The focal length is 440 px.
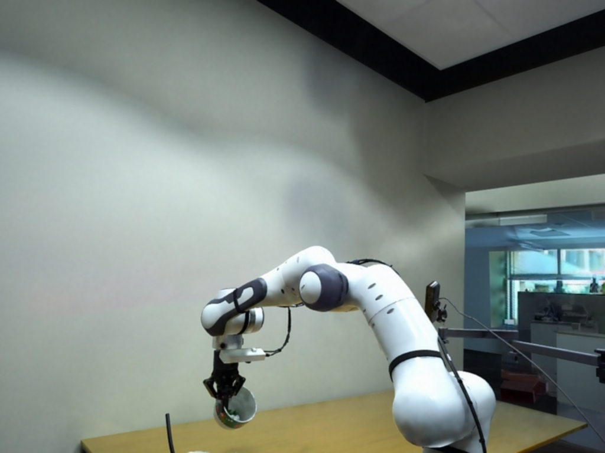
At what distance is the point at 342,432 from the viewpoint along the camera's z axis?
1814mm

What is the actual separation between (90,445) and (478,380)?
1344mm

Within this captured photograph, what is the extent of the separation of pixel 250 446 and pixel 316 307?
37.05 inches

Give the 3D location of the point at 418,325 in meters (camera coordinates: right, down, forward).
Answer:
(0.216, 0.185, 0.817)

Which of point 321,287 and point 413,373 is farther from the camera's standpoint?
point 321,287

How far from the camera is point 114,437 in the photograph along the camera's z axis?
1591 mm

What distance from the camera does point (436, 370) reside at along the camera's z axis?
748 mm

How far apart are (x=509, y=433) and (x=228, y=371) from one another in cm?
140.6

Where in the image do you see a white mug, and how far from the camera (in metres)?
(243, 400), 1.401 metres

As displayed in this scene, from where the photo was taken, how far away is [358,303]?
35.50 inches

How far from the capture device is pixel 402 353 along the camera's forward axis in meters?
0.794

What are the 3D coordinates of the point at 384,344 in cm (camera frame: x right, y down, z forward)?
(15.5, 22.5, 83.5)

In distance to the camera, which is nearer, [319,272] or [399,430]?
[399,430]

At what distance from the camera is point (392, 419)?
2.044m

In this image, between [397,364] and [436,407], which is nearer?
[436,407]

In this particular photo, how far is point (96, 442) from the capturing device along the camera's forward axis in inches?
60.26

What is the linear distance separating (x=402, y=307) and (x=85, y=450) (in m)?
1.291

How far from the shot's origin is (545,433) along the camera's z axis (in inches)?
78.28
